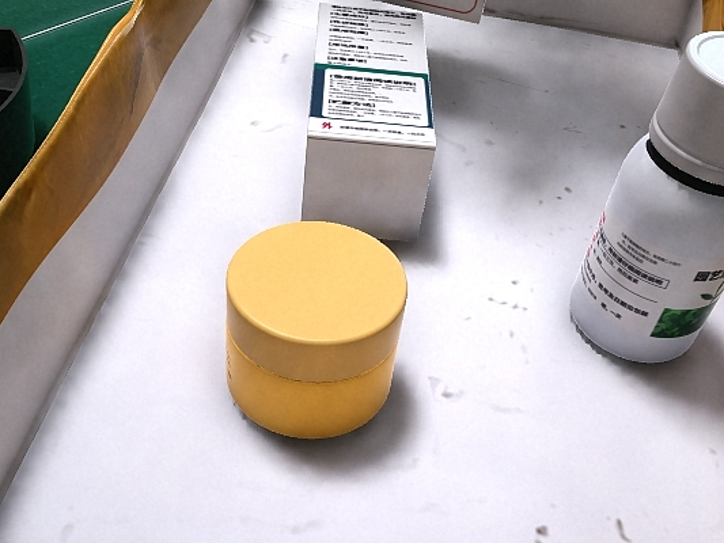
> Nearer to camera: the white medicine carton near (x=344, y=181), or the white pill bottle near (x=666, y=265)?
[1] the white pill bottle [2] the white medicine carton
[1]
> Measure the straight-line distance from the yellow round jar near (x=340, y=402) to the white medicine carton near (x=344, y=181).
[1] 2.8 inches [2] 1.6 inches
[1]
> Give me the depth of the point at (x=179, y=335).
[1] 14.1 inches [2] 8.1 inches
[2]
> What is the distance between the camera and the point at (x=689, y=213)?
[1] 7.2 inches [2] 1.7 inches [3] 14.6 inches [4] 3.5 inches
[1]
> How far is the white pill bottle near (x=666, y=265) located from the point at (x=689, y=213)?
0.6 inches
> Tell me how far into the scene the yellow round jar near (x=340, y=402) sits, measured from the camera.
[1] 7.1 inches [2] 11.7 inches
[1]
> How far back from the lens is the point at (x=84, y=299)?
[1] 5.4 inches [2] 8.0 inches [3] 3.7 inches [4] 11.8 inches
[2]
